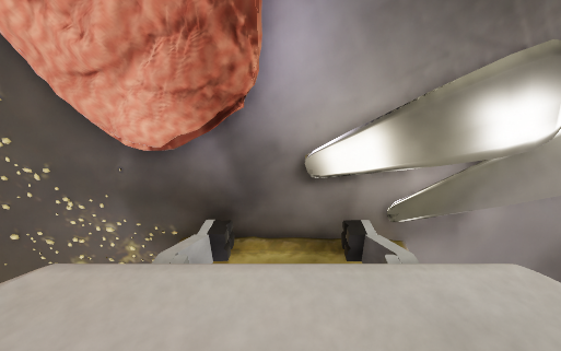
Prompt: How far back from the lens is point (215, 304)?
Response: 3.0 inches.

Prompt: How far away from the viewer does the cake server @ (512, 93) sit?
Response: 4.2 inches.

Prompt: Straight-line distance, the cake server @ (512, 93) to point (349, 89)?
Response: 2.9 inches.

